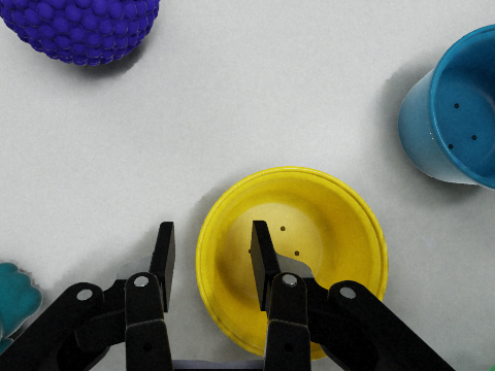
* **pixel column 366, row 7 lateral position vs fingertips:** Right 9.4 centimeters.
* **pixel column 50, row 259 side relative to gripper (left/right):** Left.
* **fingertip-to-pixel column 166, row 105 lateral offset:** Left 2.7 centimeters.
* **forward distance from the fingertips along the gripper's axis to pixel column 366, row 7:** 9.4 centimeters.
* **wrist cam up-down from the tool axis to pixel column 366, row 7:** Up 10.2 centimeters.
